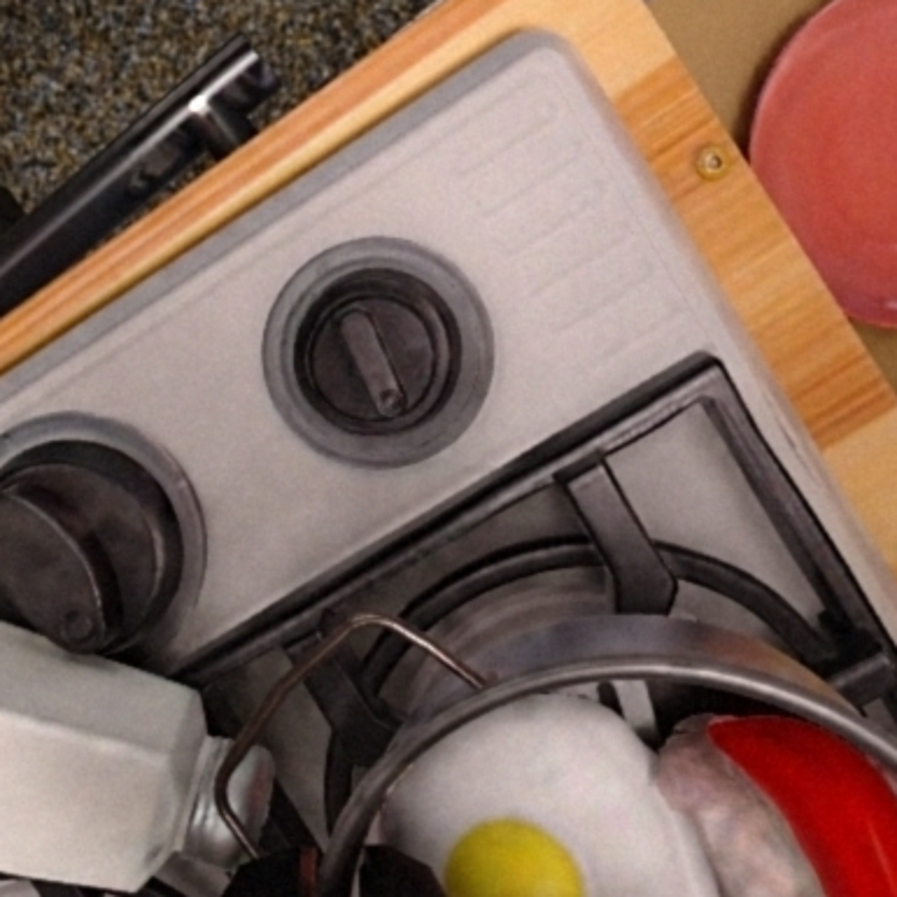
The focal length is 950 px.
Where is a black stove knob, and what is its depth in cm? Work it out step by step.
Position in the image: (99, 511)
Edge pixels: (39, 633), (118, 449)
Apparent size = sqrt((118 - 39)**2 + (633 - 449)**2) = 200 px
Real size ~ 4.1 cm
Depth = focal length * real size / apparent size = 950 * 4.1 / 200 = 19.5 cm
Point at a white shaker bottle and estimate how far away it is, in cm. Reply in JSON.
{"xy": [85, 790], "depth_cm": 17.5}
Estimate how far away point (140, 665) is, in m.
0.215
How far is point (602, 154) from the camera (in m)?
0.193
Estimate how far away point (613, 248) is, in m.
0.195
